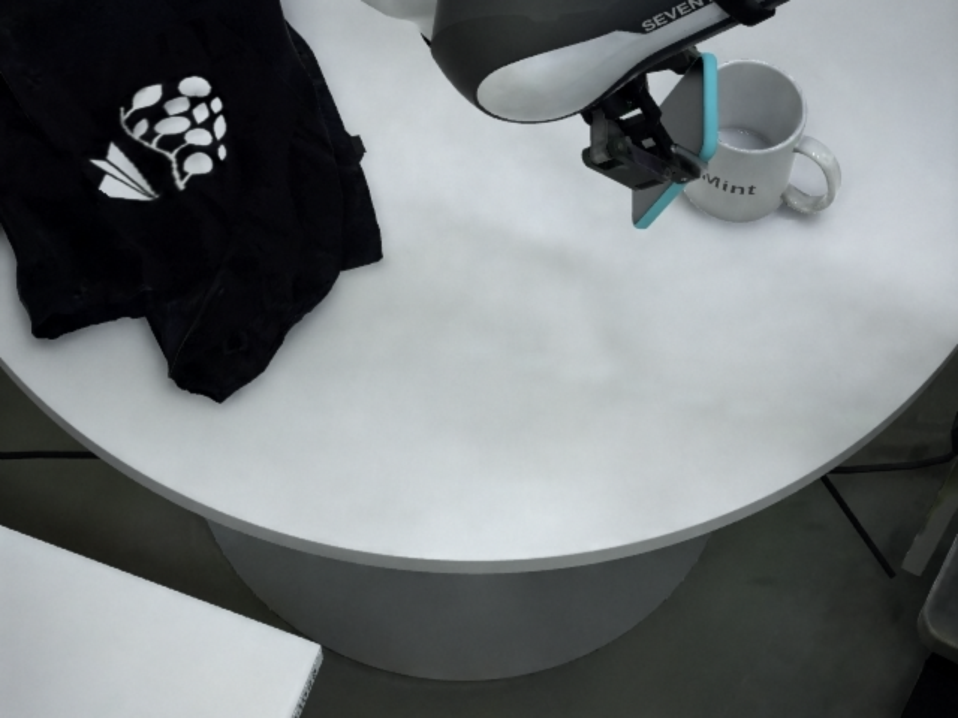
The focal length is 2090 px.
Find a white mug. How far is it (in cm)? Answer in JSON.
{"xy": [735, 187], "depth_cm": 154.0}
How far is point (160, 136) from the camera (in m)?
1.563
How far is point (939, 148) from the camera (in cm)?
161.7
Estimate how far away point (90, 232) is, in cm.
152.5
